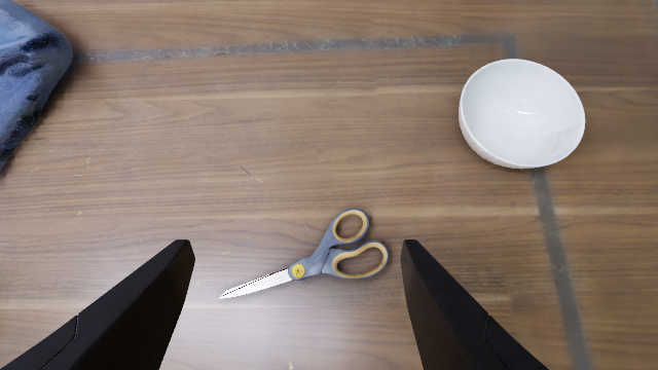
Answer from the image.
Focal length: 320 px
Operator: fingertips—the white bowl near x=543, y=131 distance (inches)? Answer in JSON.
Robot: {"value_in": 16.5}
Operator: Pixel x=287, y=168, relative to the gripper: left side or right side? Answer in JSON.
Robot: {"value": "left"}
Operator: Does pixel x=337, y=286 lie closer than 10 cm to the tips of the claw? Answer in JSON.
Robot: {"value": false}
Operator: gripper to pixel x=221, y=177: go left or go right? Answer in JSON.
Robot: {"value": "left"}
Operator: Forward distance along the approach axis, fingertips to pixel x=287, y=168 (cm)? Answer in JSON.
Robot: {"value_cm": 28.6}
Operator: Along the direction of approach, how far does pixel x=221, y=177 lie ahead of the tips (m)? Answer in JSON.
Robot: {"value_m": 0.278}
